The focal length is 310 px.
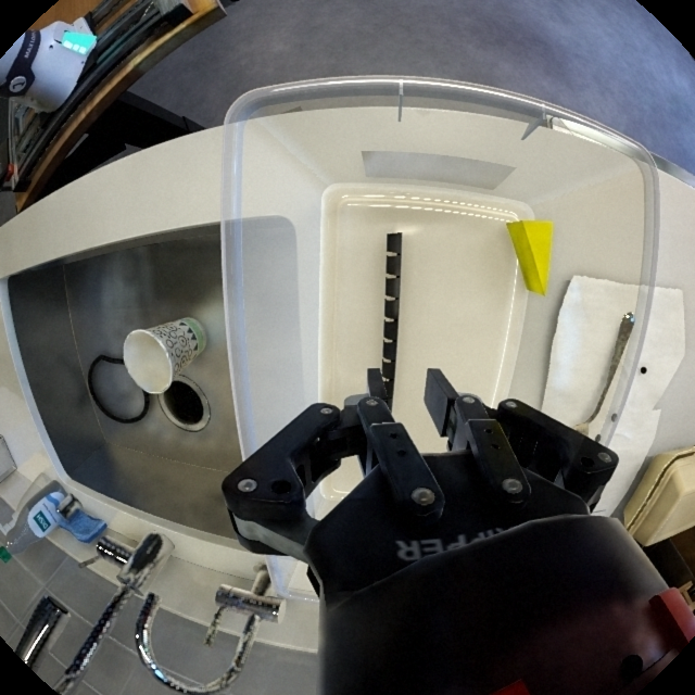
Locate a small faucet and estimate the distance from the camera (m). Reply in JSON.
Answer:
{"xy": [238, 603], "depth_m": 0.291}

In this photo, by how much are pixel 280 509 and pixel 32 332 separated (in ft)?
2.107

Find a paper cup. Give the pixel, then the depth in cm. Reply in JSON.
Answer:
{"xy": [143, 355], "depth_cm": 37.7}

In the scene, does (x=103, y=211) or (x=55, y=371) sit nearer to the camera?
(x=103, y=211)

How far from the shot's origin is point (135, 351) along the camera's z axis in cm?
35.9

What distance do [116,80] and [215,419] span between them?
629 millimetres

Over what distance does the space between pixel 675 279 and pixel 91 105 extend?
861 millimetres

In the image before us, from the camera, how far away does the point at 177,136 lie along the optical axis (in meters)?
0.587

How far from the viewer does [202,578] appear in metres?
0.373

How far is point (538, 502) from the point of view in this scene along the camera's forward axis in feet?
0.225

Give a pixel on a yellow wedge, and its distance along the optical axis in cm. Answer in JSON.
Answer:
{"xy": [533, 244], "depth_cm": 16.9}

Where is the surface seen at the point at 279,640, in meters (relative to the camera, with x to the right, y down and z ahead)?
(-0.094, 0.406, 0.288)

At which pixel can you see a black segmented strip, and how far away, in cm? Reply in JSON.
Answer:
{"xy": [396, 242], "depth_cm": 19.8}

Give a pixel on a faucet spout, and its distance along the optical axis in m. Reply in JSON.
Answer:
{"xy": [148, 614], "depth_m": 0.181}

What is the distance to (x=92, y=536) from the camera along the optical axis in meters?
0.370

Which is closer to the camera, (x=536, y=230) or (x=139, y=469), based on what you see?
(x=536, y=230)

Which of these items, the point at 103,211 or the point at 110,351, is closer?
the point at 103,211

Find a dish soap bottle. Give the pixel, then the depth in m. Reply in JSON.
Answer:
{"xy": [40, 508], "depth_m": 0.335}

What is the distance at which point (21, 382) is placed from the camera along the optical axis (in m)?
0.336

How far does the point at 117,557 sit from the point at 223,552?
0.184m

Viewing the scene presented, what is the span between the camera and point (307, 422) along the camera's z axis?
0.108 meters

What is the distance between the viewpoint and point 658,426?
0.231 meters

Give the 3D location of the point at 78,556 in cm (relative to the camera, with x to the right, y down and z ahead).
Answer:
(-50.7, 39.4, 33.2)
